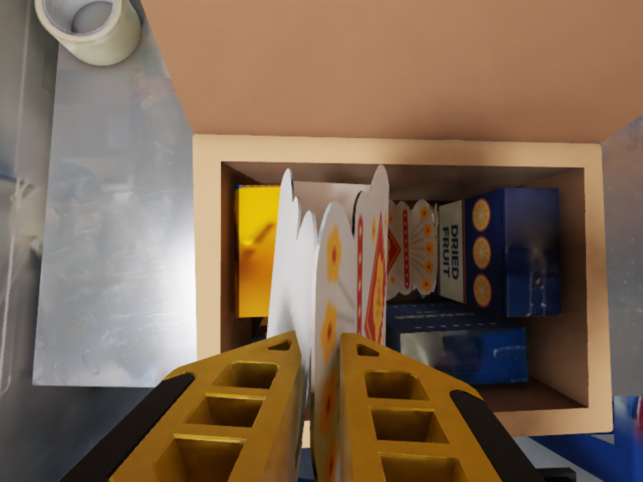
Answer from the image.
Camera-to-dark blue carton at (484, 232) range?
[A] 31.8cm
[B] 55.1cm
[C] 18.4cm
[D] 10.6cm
[A] 31.8cm
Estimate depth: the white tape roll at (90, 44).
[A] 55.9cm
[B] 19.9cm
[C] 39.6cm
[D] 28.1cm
[C] 39.6cm
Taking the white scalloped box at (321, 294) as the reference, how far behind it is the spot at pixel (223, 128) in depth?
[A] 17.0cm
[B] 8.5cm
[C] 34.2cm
[A] 17.0cm
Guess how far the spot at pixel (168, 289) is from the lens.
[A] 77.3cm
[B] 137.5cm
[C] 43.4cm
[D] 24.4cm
[C] 43.4cm
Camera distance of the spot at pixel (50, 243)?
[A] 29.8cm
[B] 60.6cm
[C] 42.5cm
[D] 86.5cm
[C] 42.5cm
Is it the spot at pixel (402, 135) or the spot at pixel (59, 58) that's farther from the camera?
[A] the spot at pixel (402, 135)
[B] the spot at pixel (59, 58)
[B] the spot at pixel (59, 58)
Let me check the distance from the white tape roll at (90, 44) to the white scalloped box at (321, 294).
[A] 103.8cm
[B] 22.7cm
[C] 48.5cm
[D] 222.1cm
[C] 48.5cm
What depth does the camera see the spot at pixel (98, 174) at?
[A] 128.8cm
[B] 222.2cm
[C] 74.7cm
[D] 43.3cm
[D] 43.3cm
